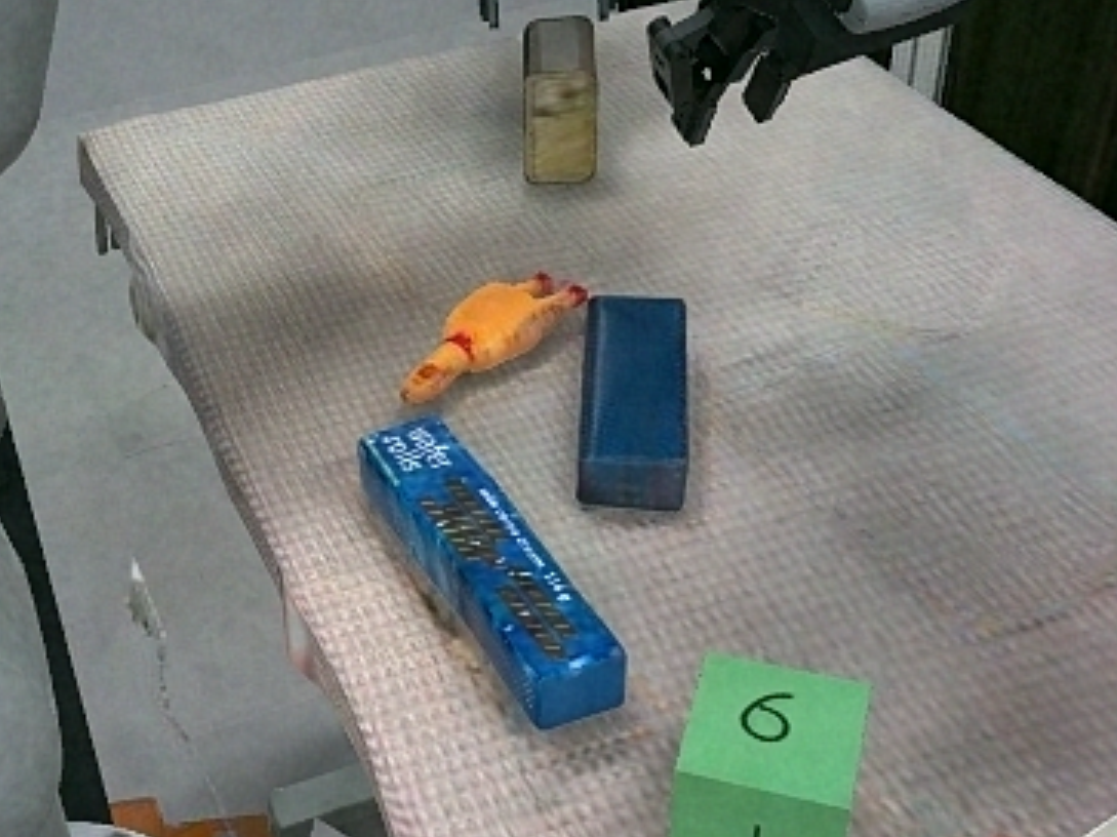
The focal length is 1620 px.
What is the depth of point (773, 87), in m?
0.908
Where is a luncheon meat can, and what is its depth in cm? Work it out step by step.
Pixel: (555, 106)
Edges: (561, 16), (561, 187)
Apparent span = 187 - 16 = 171 px
Actual span ~ 12.6 cm
Distance = focal length * actual span / apparent span = 1620 * 12.6 / 171 = 119.4 cm
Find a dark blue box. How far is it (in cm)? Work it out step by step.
Pixel: (638, 373)
Edges: (582, 403), (688, 403)
Apparent span = 688 - 582 = 106 px
Actual span ~ 5.8 cm
Distance = focal length * actual span / apparent span = 1620 * 5.8 / 106 = 88.6 cm
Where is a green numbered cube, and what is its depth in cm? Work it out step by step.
Pixel: (776, 773)
Edges: (677, 765), (851, 799)
Apparent span = sqrt((851 - 677)**2 + (799 - 765)**2) = 177 px
Actual span ~ 6.8 cm
Distance = focal length * actual span / apparent span = 1620 * 6.8 / 177 = 62.2 cm
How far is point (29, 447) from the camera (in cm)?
216.2
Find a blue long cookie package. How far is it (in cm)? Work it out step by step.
Pixel: (441, 509)
Edges: (448, 602), (538, 537)
Apparent span = sqrt((538 - 448)**2 + (602 - 537)**2) = 111 px
Actual span ~ 5.7 cm
Distance = focal length * actual span / apparent span = 1620 * 5.7 / 111 = 83.2 cm
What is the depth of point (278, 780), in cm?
168.0
